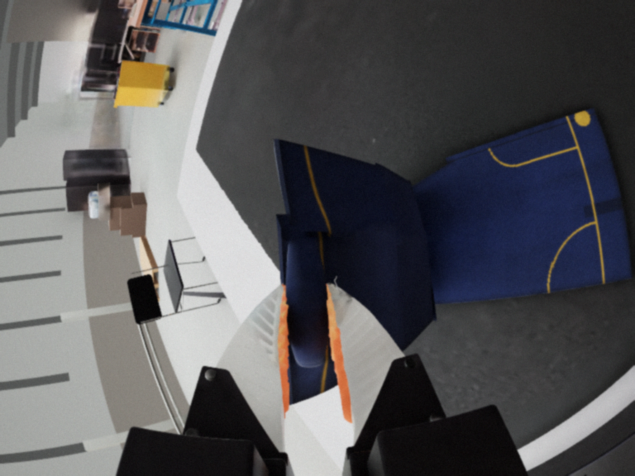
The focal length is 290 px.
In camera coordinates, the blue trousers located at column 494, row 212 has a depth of 0.24 m.
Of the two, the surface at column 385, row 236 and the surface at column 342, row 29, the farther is the surface at column 342, row 29.
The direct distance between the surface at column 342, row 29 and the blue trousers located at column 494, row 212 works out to 0.34 m.
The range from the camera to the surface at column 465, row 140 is 0.27 m.
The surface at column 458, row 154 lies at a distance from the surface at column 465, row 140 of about 0.02 m.
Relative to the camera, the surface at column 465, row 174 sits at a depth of 0.26 m.
